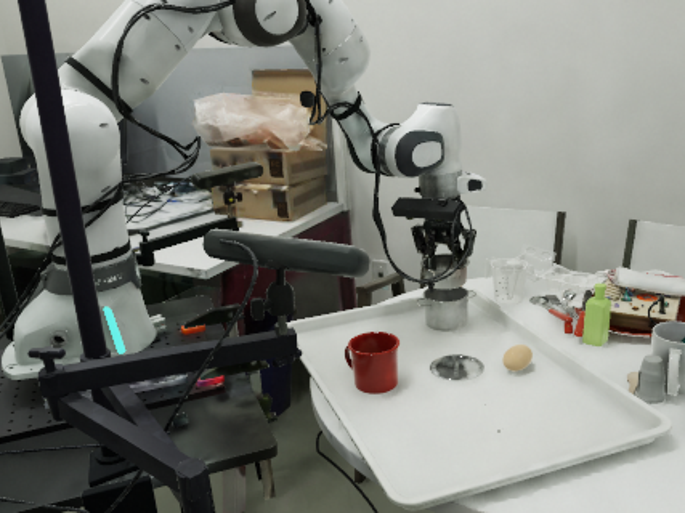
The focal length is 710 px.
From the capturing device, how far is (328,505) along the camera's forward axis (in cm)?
209.4

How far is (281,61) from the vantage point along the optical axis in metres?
2.487

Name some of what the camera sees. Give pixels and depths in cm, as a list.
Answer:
- clear plastic packaging [571, 281]: 161.0 cm
- red mug [366, 350]: 129.1 cm
- white tray [445, 451]: 106.2 cm

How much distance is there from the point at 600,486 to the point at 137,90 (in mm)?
850

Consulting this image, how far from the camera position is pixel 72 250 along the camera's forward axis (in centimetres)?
80.8

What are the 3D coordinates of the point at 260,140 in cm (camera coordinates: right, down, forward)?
(-27.3, -38.8, 236.9)

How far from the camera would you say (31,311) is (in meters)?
1.043

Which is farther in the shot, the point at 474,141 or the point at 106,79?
the point at 474,141

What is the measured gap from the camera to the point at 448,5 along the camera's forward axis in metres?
2.181

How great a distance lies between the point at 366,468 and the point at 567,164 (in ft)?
4.559

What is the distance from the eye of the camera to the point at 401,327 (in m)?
1.490

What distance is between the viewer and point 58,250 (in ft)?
3.343

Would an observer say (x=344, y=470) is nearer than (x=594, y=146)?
No

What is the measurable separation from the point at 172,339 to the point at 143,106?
1.924m

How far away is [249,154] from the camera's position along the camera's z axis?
238.4cm

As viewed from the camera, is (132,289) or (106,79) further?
(132,289)

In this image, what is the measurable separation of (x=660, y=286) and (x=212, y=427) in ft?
3.115

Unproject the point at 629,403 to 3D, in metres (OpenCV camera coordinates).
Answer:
(0.453, 0.232, 1.112)
